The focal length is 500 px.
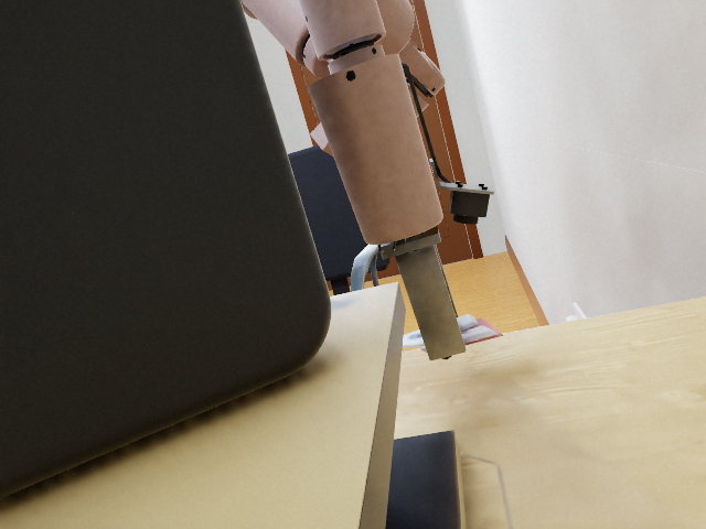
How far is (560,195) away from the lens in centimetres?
104.5

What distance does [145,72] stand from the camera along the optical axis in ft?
0.509

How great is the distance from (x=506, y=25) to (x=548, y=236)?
551mm

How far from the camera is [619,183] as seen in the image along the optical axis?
0.628 meters

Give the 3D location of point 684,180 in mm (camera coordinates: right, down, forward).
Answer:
(290, -74, 440)

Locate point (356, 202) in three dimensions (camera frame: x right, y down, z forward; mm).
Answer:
(2, -35, 284)

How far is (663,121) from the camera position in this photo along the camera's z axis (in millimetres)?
456

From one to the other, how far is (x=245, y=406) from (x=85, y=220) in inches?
3.20

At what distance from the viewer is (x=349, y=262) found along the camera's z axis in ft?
6.243

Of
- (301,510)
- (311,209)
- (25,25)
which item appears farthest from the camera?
(311,209)

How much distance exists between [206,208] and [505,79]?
1.536 m

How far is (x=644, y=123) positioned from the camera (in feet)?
1.646

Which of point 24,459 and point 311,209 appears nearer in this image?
point 24,459

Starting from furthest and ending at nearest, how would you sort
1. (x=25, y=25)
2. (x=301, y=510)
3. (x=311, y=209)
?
(x=311, y=209)
(x=25, y=25)
(x=301, y=510)

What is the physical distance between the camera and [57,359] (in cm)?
15.4

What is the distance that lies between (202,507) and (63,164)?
10.6 centimetres

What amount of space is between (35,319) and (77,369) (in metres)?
0.020

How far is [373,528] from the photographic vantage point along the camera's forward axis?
0.116 metres

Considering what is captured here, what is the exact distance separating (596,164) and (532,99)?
0.473m

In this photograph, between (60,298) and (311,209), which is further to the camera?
(311,209)

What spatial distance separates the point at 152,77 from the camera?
0.512 ft

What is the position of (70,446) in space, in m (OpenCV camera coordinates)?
(-0.089, 0.057, 0.158)
